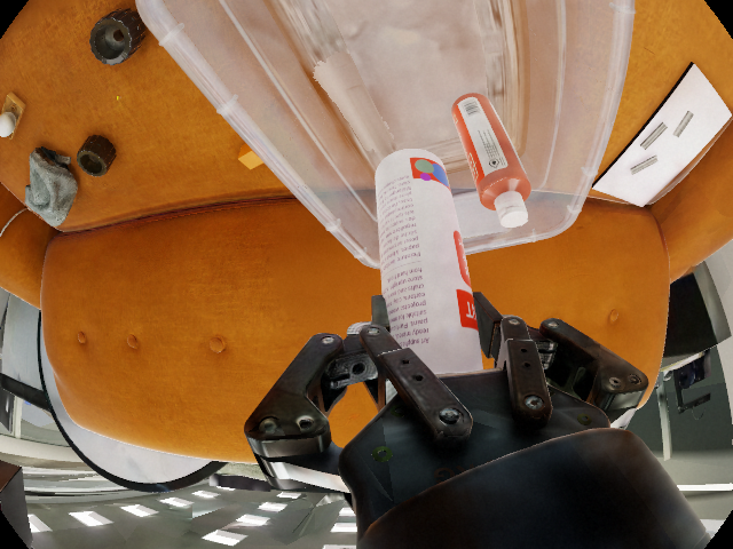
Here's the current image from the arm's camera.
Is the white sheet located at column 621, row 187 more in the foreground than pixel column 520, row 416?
no
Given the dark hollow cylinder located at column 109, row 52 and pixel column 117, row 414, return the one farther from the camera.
pixel column 117, row 414
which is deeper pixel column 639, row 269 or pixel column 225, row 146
pixel column 639, row 269
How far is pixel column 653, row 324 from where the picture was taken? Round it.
0.44 metres
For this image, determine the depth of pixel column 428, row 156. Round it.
0.18 metres
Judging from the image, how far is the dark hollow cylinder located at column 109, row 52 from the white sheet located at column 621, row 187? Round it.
0.77 metres
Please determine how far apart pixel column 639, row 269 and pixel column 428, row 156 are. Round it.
0.58 metres
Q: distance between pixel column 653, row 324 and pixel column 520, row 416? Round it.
0.71 metres
